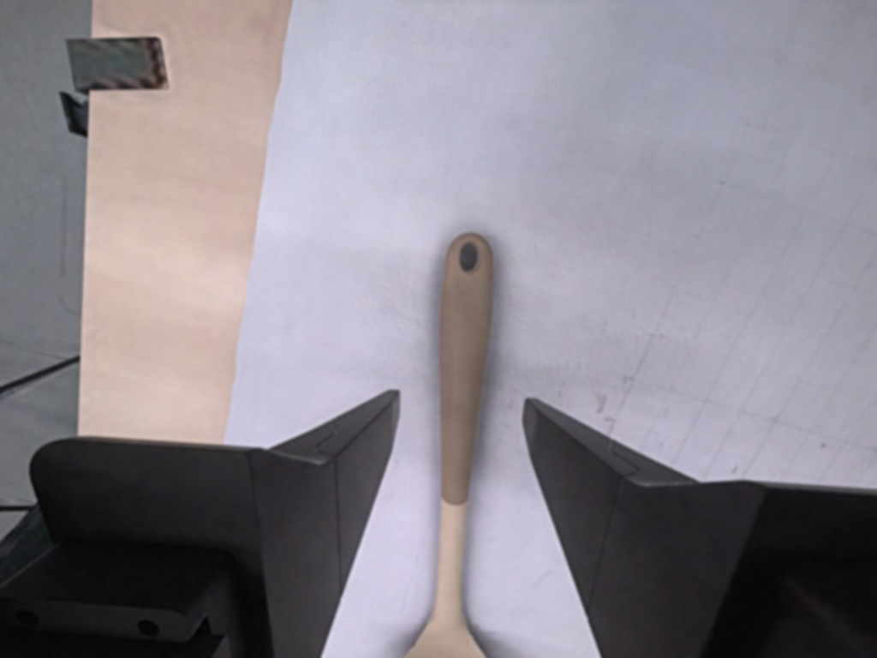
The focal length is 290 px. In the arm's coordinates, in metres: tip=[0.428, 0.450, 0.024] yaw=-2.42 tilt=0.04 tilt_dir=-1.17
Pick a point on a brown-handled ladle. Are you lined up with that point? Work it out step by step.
Brown-handled ladle: pixel (468, 320)
Going straight down, the gripper lands at: (458, 383)
Offset right in the picture ≈ 0.003 m
Offset up in the picture ≈ 0.029 m
Picture right, in the arm's axes = (cos(yaw), sin(yaw)) = (cos(-2.42), sin(-2.42)) = (-0.751, -0.661)
Picture up, in the arm's axes = (-sin(yaw), cos(yaw)) = (0.661, -0.751)
Move = offset right · picture right + offset up · picture up = 0.003 · (-0.751, -0.661) + 0.029 · (0.661, -0.751) = (0.017, -0.024) m
Target = tip + move = (0.428, 0.450) + (0.017, -0.024) = (0.445, 0.426) m
Length of the move = √(0.017² + (-0.024)²) = 0.029 m
Lined up (within 0.02 m)? 0.029 ≥ 0.02, so no
